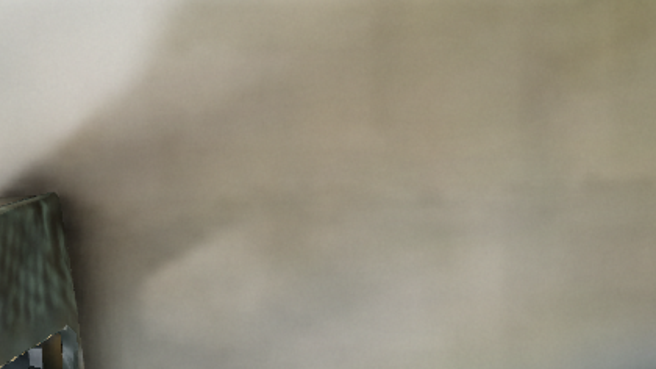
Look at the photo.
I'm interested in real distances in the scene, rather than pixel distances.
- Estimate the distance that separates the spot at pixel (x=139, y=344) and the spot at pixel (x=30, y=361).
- 1.0 cm
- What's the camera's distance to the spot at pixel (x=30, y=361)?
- 8.2 cm
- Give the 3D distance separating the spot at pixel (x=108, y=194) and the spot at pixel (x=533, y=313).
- 3.6 cm
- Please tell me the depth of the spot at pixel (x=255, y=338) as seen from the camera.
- 9.2 cm
